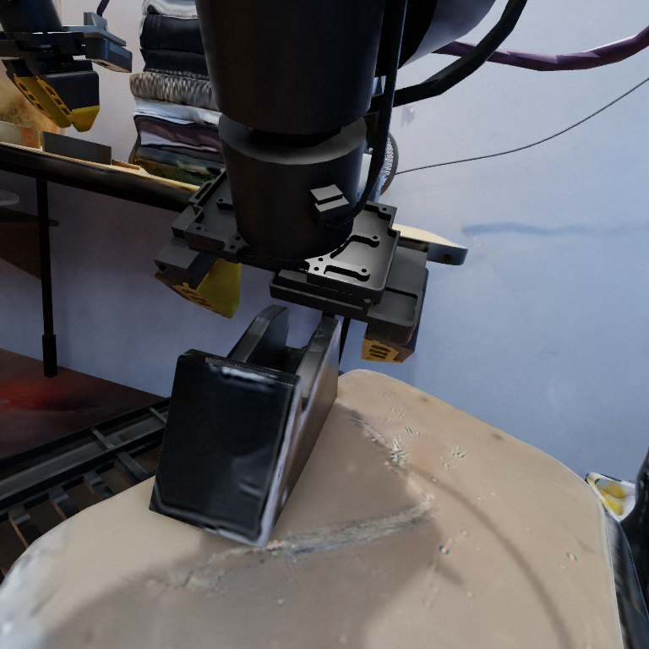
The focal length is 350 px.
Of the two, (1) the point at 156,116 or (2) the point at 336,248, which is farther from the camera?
(1) the point at 156,116

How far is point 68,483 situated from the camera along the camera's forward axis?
0.18m

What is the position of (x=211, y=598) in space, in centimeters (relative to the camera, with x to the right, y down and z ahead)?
(-4.5, 10.9, 14.0)

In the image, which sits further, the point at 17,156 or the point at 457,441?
the point at 17,156

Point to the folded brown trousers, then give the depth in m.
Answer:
(173,139), 0.402 m

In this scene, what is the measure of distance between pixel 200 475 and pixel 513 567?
0.547ft

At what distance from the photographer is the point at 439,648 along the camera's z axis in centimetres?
14.1

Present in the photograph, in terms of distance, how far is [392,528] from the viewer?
190 mm

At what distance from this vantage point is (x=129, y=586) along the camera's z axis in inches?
5.44

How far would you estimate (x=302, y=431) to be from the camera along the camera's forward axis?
0.669 ft

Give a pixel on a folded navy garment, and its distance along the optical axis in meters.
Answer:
[153,57], 0.390 meters

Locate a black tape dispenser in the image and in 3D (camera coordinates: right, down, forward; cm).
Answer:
(246, 481), at (-3.5, 7.1, 15.9)

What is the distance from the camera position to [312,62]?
0.10 m

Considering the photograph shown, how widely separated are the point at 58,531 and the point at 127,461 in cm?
5.1

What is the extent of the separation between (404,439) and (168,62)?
0.46 m

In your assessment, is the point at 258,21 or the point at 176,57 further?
the point at 176,57

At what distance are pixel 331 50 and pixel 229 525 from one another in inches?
7.30

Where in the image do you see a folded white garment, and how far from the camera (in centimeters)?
(182, 115), 39.9 centimeters

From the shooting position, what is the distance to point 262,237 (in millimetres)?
150

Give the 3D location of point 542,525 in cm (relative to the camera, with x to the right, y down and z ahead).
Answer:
(13.4, 12.3, 21.6)

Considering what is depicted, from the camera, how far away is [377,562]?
0.556ft

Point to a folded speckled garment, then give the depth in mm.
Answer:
[157, 82], 392 mm
